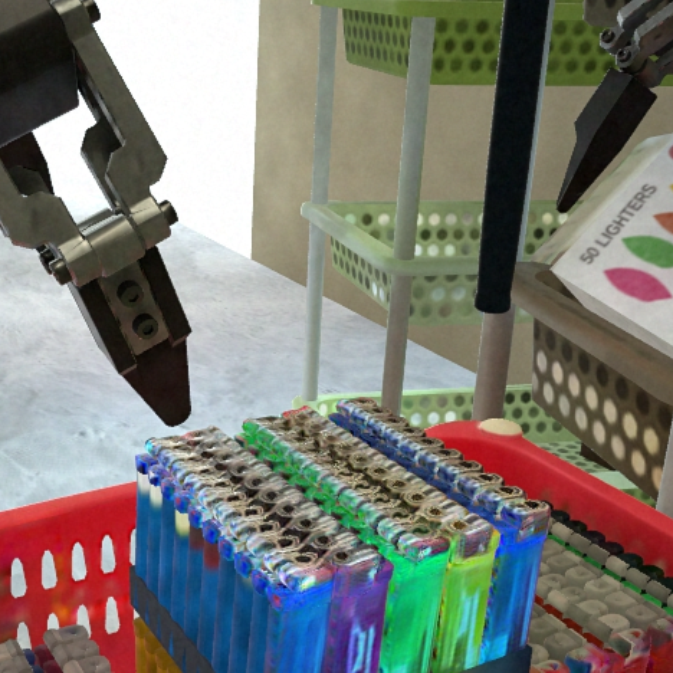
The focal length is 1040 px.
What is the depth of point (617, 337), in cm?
64.7
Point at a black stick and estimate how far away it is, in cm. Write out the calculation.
Position in the image: (489, 292)
Opposite edges: (489, 144), (531, 149)
Size in pixels = sqrt((531 - 489)**2 + (149 - 144)**2) = 42 px
True size ~ 2.8 cm
Depth = focal length * true size / size in pixels = 1040 * 2.8 / 42 = 69.3 cm
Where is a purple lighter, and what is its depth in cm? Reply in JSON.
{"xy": [350, 623], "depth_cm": 36.4}
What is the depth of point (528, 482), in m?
0.610
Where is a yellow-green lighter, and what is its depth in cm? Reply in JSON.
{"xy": [469, 609], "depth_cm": 39.2}
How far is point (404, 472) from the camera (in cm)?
42.7
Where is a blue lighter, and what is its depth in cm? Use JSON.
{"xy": [307, 636], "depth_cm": 35.6}
